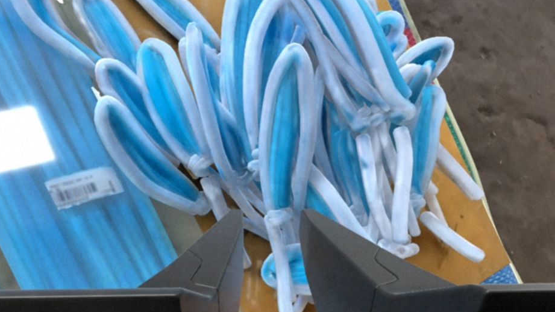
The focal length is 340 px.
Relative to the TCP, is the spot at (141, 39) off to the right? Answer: no
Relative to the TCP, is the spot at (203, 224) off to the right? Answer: no
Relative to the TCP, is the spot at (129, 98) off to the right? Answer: no
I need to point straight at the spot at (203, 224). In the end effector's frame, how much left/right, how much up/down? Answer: 1.3 inches left, 1.8 inches down
